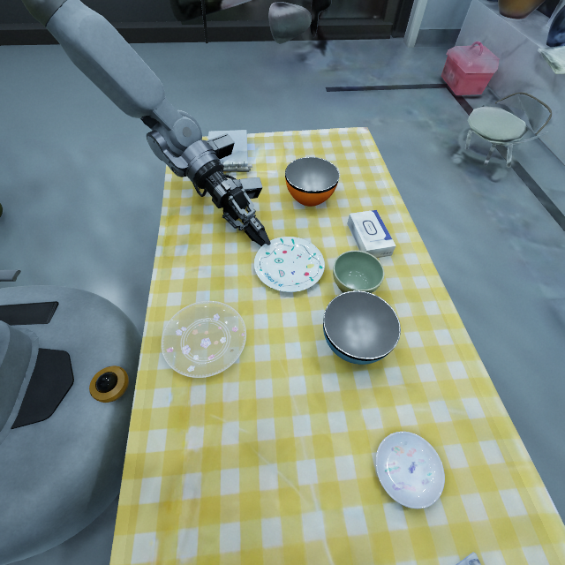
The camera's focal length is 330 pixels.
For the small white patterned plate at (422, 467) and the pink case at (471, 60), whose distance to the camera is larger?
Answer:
the pink case
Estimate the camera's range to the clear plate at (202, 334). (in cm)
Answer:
58.6 centimeters
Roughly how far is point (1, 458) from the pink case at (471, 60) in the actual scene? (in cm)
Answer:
238.2 centimeters
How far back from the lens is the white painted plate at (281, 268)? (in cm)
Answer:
67.0 centimeters
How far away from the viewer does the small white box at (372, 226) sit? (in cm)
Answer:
70.4 centimeters
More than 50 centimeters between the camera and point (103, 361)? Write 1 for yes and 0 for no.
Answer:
1
